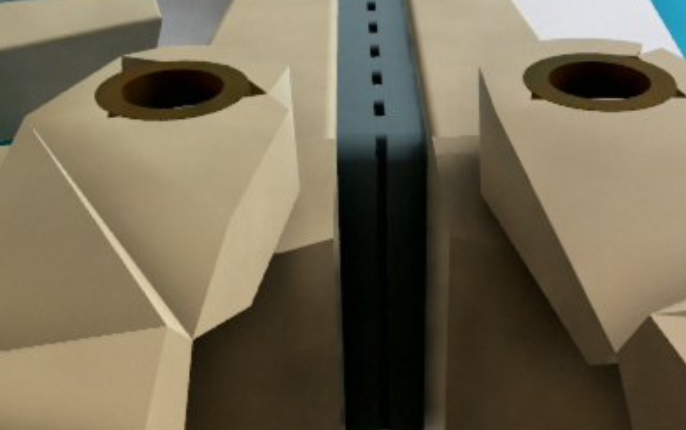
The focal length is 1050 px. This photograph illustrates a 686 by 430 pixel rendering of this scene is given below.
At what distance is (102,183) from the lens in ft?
0.116

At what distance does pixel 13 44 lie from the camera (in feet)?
0.345

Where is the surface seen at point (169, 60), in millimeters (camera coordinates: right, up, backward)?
(-7, 6, -44)

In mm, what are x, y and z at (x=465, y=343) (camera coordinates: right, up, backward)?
(5, -5, -42)

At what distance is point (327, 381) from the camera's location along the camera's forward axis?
0.043m

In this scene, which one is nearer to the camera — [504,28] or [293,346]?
[293,346]

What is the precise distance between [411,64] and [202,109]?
2.3 centimetres

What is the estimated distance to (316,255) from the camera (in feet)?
0.131

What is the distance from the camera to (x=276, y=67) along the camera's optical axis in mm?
43

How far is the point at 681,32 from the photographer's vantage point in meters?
0.137

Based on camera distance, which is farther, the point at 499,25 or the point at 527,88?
the point at 499,25

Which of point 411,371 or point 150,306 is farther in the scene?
point 411,371

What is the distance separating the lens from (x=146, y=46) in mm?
115

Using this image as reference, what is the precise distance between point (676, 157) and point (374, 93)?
0.023 metres

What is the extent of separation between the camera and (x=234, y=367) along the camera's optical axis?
0.137 ft

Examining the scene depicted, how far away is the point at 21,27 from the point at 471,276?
79mm

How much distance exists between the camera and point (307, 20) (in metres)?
0.064

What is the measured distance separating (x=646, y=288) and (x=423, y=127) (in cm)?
2.3

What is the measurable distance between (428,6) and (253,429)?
3.3 centimetres

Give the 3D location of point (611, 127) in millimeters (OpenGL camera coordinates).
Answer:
(10, 3, -37)
